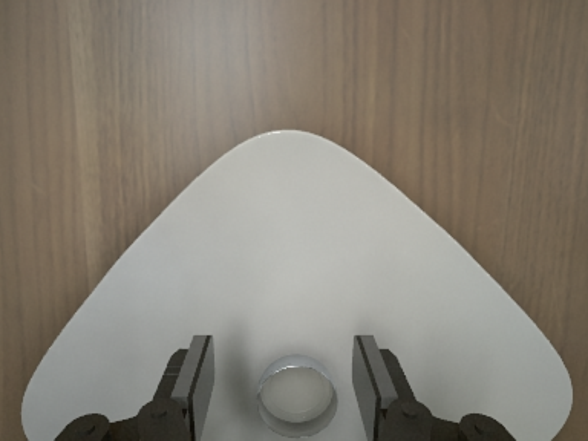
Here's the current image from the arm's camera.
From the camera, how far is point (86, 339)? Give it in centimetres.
19.6 centimetres
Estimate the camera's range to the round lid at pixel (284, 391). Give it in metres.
0.216 metres
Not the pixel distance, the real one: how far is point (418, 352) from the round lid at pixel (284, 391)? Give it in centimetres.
7.0 centimetres
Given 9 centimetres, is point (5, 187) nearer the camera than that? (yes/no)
no
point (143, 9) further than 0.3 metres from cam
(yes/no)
no
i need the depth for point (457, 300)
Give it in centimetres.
20.3 centimetres
